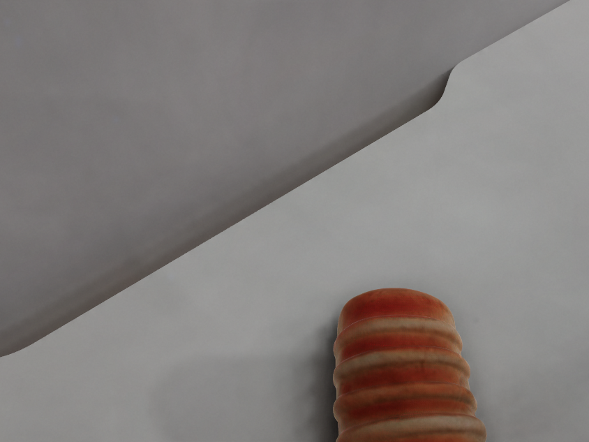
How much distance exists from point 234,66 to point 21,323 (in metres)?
0.188

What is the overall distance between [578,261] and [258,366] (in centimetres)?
19.3

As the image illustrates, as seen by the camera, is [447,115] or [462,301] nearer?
[462,301]

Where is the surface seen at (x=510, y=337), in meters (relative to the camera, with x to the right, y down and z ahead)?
(0.114, 0.061, 0.294)

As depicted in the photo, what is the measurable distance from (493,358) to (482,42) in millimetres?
268

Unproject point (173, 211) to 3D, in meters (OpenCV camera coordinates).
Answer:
(-0.073, -0.006, 0.341)

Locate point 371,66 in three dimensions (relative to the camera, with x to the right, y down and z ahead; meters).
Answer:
(0.051, -0.103, 0.373)

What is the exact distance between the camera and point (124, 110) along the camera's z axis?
0.894ft

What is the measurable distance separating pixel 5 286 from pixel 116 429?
9.6 cm

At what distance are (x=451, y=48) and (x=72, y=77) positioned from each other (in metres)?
0.285

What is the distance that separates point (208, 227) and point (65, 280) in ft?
0.310

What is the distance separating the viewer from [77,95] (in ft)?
0.826

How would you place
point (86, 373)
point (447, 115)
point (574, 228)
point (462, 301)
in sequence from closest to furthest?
point (86, 373) → point (462, 301) → point (574, 228) → point (447, 115)

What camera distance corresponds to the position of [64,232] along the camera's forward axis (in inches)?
11.71

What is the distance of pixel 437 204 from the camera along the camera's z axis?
0.351m

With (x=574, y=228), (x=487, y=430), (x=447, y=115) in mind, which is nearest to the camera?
(x=487, y=430)

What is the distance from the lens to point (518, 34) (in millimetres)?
460

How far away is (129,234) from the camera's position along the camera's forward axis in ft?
1.082

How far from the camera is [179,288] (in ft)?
1.042

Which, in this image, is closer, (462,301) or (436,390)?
(436,390)

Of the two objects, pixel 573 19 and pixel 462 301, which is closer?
pixel 462 301

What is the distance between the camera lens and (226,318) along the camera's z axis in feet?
1.001

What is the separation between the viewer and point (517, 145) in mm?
381
